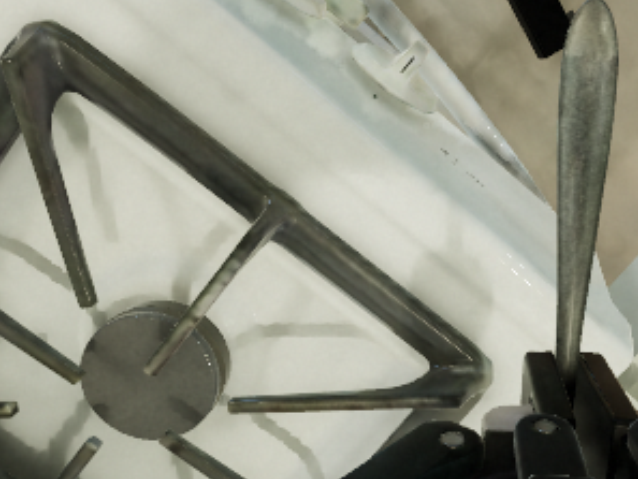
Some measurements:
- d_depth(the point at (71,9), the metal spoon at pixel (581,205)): 15.6 centimeters
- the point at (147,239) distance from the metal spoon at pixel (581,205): 25.6 centimeters
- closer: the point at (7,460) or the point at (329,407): the point at (329,407)
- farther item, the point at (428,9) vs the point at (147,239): the point at (428,9)
